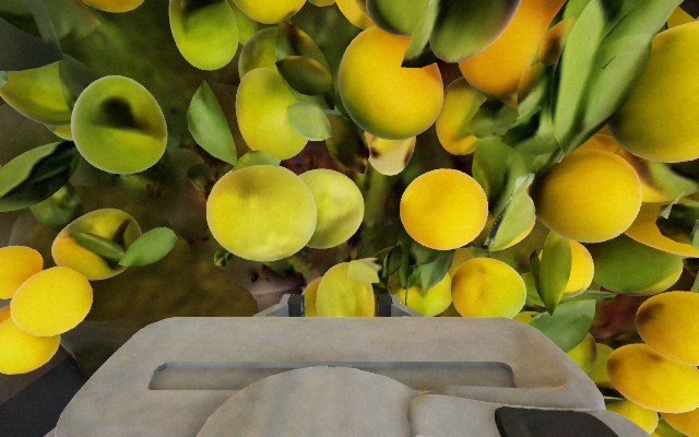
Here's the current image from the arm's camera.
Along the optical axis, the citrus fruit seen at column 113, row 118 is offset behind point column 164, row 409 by 85 millimeters.
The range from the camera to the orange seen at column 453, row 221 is 168 millimeters.
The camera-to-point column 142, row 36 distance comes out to 306 millimeters.
